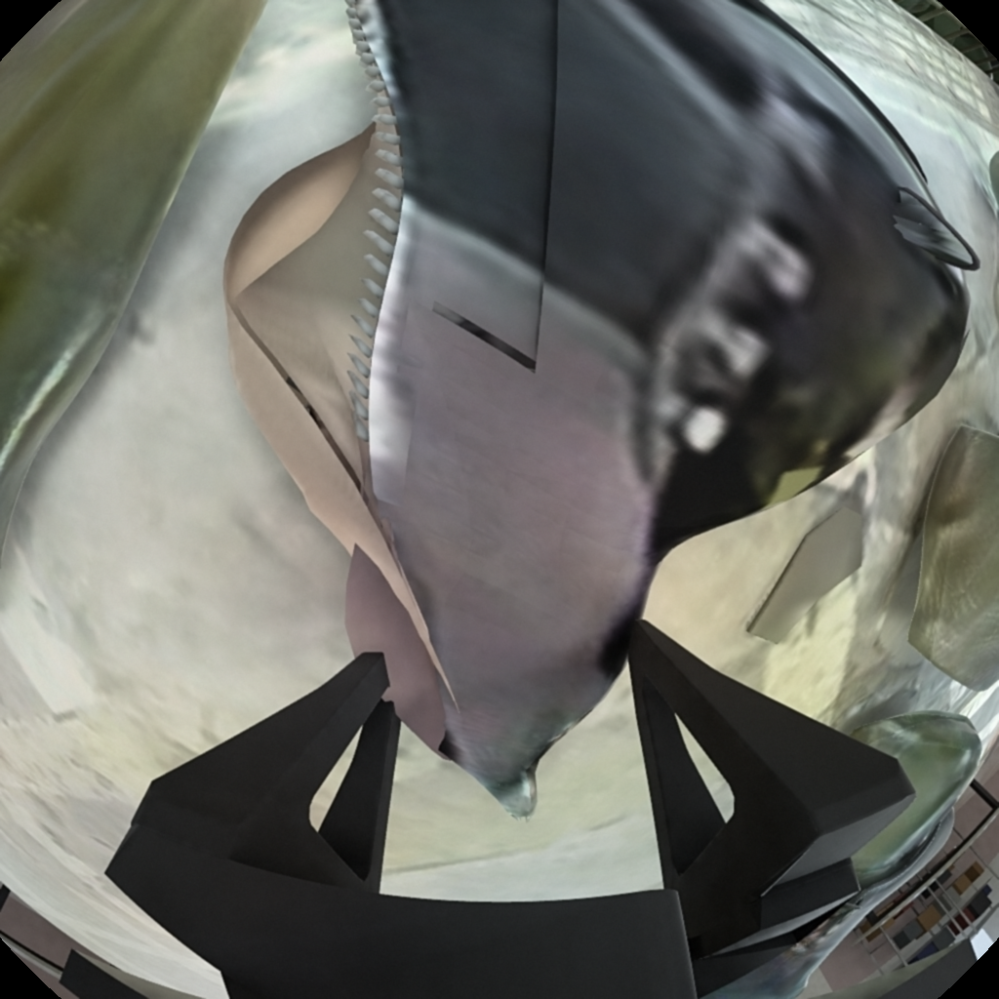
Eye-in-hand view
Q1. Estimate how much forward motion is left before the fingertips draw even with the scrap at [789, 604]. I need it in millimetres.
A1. 38 millimetres

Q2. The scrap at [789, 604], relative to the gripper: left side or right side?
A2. right

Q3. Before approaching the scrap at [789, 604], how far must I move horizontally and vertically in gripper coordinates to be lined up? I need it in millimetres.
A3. right 113 millimetres; down 22 millimetres

